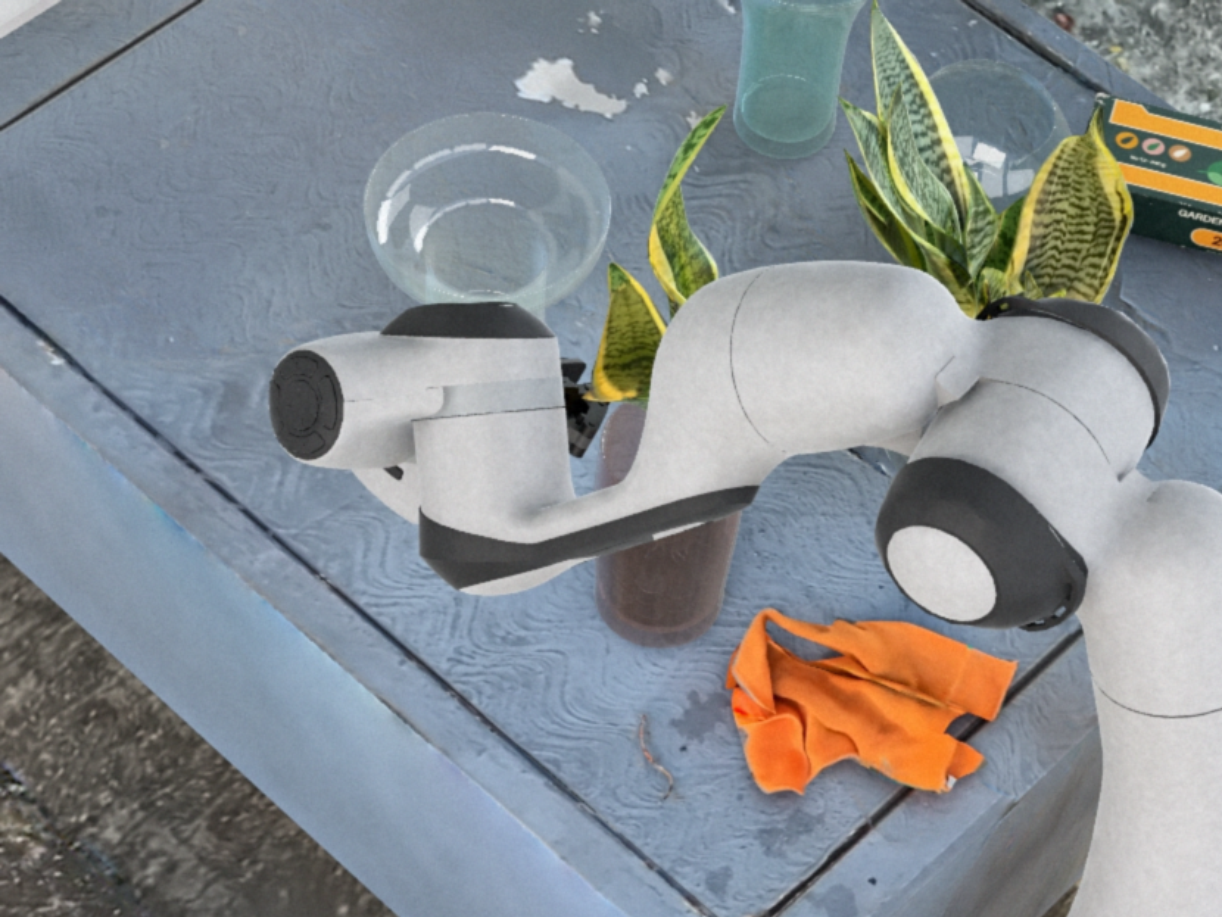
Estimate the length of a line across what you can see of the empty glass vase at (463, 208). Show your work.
Actual size ~ 18.9 cm
Endpoints: (363, 194), (607, 229)
Size in pixels = sqrt((607 - 363)**2 + (229 - 194)**2) = 246 px
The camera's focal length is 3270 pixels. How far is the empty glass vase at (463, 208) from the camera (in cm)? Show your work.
Depth = focal length * actual size / size in pixels = 3270 * 18.9 / 246 = 251.2 cm
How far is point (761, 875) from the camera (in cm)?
236.2
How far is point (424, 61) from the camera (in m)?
2.808
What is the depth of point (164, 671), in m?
2.719
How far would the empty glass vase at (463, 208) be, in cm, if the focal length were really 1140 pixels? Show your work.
Depth = focal length * actual size / size in pixels = 1140 * 18.9 / 246 = 87.6 cm
